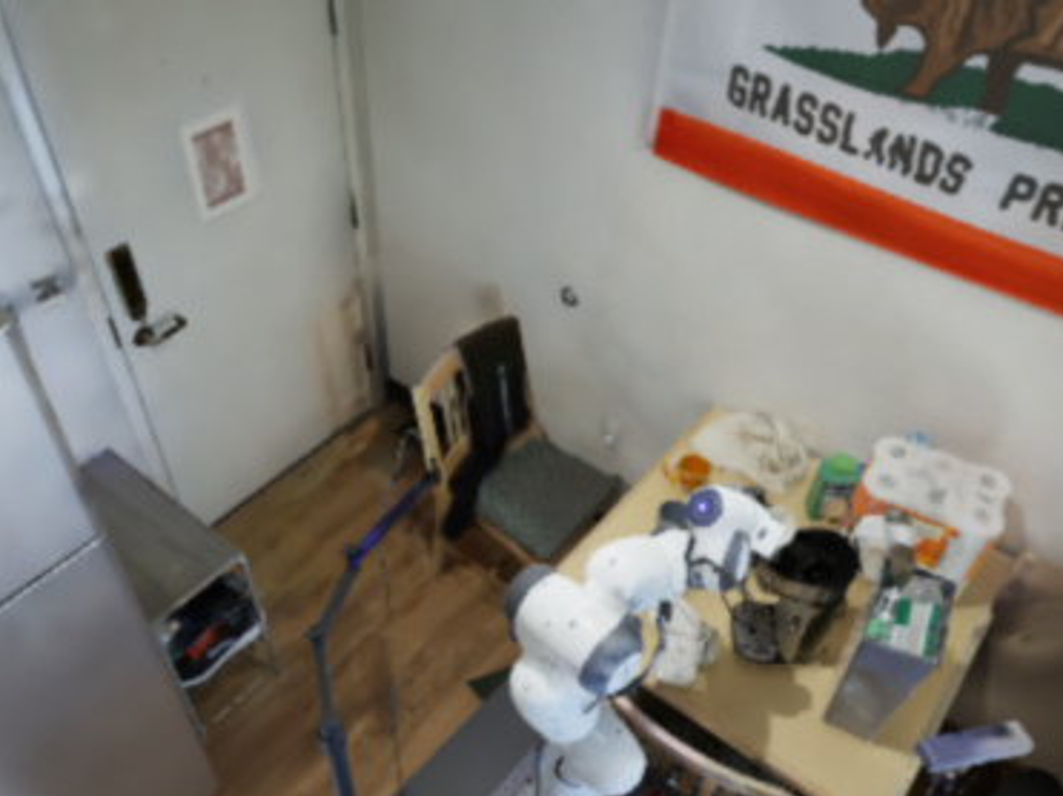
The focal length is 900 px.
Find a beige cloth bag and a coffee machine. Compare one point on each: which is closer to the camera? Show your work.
Beige cloth bag: pixel (749, 448), depth ≈ 244.7 cm
Coffee machine: pixel (800, 622), depth ≈ 194.4 cm
Compare the depths: 194.4 < 244.7
Closer: coffee machine
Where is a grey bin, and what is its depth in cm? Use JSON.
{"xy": [878, 680], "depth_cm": 178.5}
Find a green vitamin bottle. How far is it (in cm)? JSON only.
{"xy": [818, 505], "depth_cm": 233.2}
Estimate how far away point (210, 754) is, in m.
2.662
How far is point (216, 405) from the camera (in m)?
2.950
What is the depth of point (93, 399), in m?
2.559
